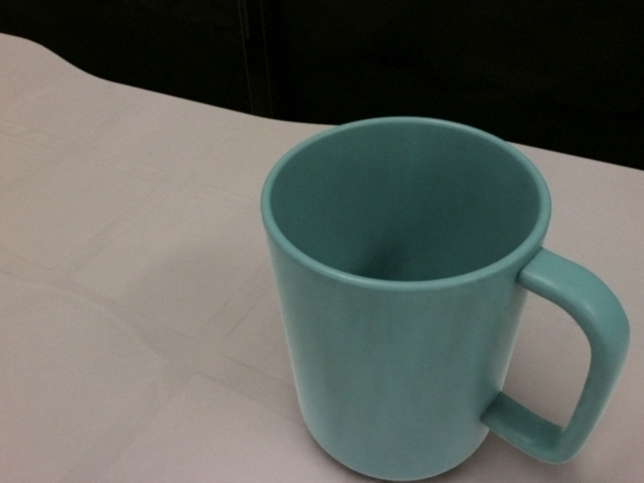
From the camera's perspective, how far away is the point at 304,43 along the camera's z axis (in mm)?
626

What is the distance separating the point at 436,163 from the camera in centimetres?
19.2

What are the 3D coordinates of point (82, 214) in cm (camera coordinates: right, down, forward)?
(-13.2, -1.5, 32.4)

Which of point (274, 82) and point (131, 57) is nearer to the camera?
point (274, 82)

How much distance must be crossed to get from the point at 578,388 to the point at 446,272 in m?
0.067

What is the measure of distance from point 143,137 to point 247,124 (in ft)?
0.223

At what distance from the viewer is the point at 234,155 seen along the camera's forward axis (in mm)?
359

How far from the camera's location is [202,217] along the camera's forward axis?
1.034 ft

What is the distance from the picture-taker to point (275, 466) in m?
0.205

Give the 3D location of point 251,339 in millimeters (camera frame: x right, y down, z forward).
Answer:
(-30, 42, 249)

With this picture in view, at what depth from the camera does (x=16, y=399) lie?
234 millimetres

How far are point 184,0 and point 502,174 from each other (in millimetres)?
590

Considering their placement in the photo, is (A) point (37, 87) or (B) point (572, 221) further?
(A) point (37, 87)

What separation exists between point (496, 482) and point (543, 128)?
0.435m

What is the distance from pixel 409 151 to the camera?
0.631ft

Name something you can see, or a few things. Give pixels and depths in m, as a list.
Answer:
- teal mug (405,253): 0.220 m

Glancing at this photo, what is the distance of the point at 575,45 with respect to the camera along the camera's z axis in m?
0.498

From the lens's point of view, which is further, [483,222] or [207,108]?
[207,108]
